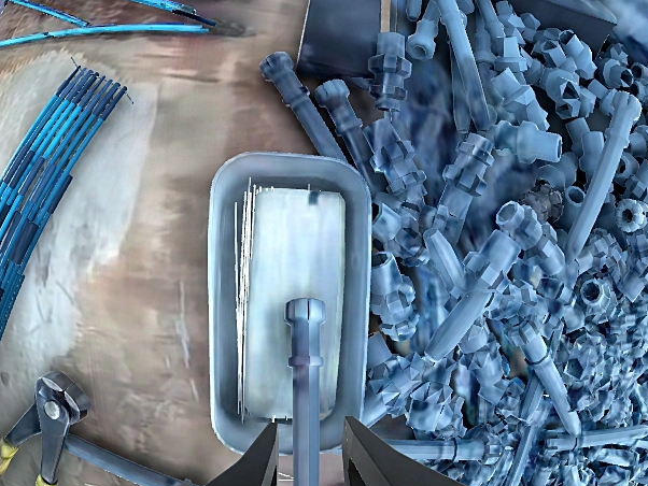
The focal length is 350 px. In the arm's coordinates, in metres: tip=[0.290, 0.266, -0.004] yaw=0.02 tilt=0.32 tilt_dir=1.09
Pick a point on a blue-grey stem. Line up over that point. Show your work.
Blue-grey stem: at (306, 385)
Spot straight below the gripper: (302, 417)
Gap right in the picture ≈ 0.002 m
Gap up in the picture ≈ 0.012 m
Picture right, in the arm's axes = (cos(yaw), sin(yaw)) = (cos(0.02), sin(0.02)) = (1.000, 0.020)
Picture up, in the arm's axes = (-sin(yaw), cos(yaw)) = (-0.020, 1.000)
Move = gap right · picture right + gap up · picture up = 0.002 · (1.000, 0.020) + 0.012 · (-0.020, 1.000) = (0.002, 0.012) m
Goal = tip + move = (0.290, 0.266) + (0.002, 0.012) = (0.292, 0.278) m
Distance to move = √(0.002² + 0.012²) = 0.012 m
Lined up before moving (within 0.02 m)? 0.012 < 0.02, so yes
